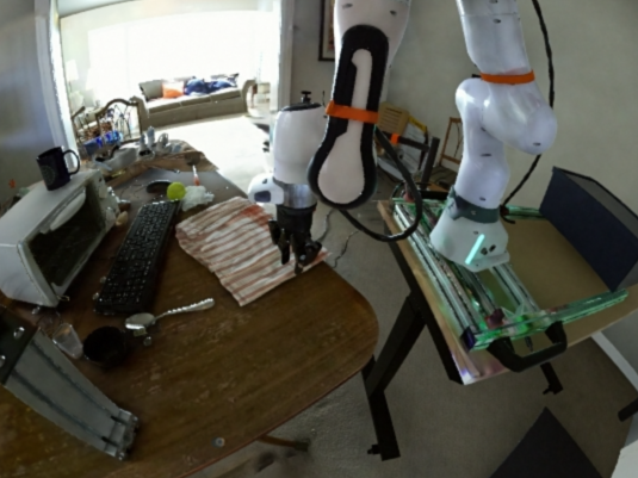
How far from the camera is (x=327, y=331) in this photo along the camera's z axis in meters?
0.555

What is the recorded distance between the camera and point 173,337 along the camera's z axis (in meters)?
0.494

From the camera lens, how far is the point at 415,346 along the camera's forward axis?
1.443 m

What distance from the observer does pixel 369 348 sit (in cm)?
53.1

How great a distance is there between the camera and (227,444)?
0.353 meters

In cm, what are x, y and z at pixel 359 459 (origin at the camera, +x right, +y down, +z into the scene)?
(18.2, 90.6, 95.3)

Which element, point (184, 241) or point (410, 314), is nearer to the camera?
point (184, 241)

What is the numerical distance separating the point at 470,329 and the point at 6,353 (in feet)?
2.237

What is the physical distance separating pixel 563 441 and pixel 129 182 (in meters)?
2.462

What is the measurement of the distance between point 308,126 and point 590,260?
3.337ft

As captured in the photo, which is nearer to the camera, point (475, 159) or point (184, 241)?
point (475, 159)

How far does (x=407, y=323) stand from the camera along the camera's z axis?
2.644 feet

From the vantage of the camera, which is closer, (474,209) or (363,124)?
(363,124)

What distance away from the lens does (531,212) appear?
0.934 m

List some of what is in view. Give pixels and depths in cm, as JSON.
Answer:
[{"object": "white toaster oven", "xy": [38, 222], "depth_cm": 41.9}, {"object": "silver spoon", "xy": [140, 317], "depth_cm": 50.7}, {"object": "black keyboard", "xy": [149, 244], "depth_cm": 67.2}]

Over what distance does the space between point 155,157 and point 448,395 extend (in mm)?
1837

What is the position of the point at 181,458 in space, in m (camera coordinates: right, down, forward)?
(-0.204, 0.333, 0.318)

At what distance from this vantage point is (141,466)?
0.287 m
